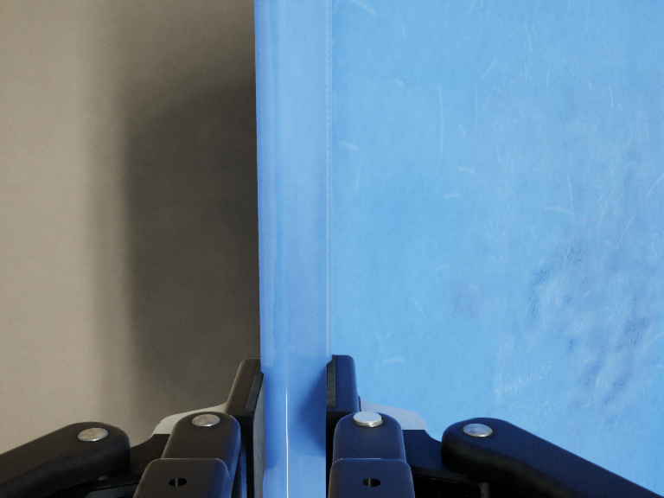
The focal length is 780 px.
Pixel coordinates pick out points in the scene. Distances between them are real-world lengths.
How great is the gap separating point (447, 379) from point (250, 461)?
10.9 centimetres

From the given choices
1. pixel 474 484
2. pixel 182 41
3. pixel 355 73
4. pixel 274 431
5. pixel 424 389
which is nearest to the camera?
pixel 474 484

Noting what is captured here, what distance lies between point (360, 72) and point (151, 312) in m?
0.14

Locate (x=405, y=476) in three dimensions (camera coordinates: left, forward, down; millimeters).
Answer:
(-10, 110, 32)

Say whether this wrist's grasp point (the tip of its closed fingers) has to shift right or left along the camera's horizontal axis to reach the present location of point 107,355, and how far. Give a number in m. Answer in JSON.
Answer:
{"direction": "left", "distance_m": 0.076}

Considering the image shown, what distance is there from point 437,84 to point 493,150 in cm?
3.1

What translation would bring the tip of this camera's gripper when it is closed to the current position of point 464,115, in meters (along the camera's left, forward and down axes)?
(-0.047, 0.047, -0.075)

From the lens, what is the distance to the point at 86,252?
0.936ft

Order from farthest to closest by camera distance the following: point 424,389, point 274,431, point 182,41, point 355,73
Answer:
1. point 182,41
2. point 424,389
3. point 355,73
4. point 274,431

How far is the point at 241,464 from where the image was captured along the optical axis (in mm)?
140

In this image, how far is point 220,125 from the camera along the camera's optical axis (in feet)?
0.94

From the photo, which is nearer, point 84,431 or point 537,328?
point 84,431

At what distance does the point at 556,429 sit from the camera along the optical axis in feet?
0.92

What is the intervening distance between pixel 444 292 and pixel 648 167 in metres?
0.11

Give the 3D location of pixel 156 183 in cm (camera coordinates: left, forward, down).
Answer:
(6.5, 28.7, -2.4)

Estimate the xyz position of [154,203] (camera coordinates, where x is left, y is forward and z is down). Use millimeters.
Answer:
(65, 288, -17)

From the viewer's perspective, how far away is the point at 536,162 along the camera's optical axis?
0.830 feet

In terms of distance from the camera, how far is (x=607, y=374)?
0.966 ft

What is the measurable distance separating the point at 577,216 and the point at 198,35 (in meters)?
0.15

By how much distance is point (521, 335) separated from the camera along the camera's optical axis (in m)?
0.26

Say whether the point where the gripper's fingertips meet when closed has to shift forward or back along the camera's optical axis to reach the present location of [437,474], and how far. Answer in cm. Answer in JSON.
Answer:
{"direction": "back", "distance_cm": 5.5}

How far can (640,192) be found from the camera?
0.29 meters

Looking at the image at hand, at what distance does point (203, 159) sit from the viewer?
11.37 inches

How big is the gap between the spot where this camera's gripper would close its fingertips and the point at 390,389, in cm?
5.2

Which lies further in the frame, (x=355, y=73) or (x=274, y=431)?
(x=355, y=73)

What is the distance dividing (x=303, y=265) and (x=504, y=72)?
110mm

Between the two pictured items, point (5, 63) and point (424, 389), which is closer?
point (424, 389)
